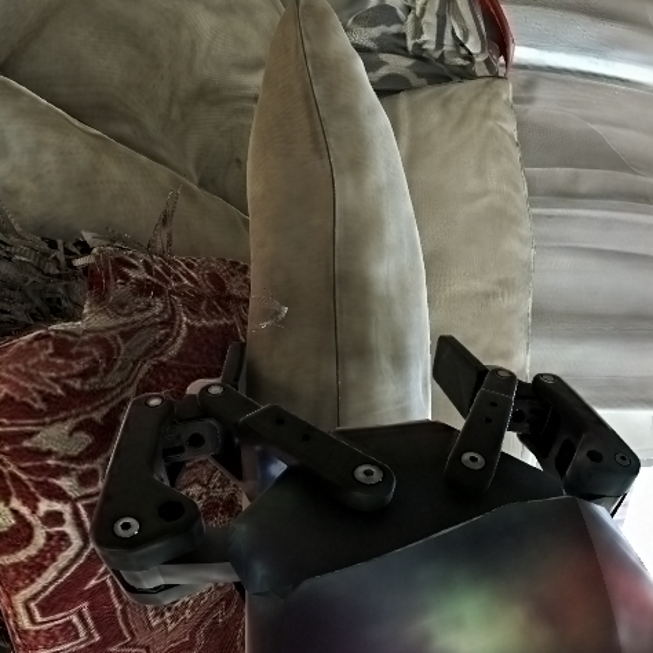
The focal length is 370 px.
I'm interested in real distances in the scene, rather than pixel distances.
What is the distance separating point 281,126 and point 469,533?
0.512 ft

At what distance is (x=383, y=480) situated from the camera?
0.071m

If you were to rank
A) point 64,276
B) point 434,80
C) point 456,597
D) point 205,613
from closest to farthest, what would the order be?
point 456,597 → point 64,276 → point 205,613 → point 434,80

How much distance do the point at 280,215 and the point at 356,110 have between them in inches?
2.33

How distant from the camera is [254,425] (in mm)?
88

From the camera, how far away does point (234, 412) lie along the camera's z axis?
9.8 centimetres

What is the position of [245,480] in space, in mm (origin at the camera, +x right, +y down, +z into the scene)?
(-23, 45, 99)

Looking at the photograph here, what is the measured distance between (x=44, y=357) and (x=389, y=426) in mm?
102

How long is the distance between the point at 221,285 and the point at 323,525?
13.0 centimetres

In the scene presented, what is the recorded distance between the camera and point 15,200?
96 mm

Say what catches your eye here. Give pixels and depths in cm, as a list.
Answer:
- red patterned folded blanket (53, 398): 8.6 cm

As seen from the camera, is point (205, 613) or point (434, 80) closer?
point (205, 613)

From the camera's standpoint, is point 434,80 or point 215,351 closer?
point 215,351

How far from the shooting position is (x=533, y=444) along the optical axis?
11.9 centimetres

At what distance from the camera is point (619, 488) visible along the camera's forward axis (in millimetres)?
73

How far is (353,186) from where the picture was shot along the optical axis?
0.459ft

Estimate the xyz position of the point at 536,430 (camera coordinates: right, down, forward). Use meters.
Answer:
(0.080, 0.039, 0.122)

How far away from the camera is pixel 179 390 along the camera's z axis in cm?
14.3
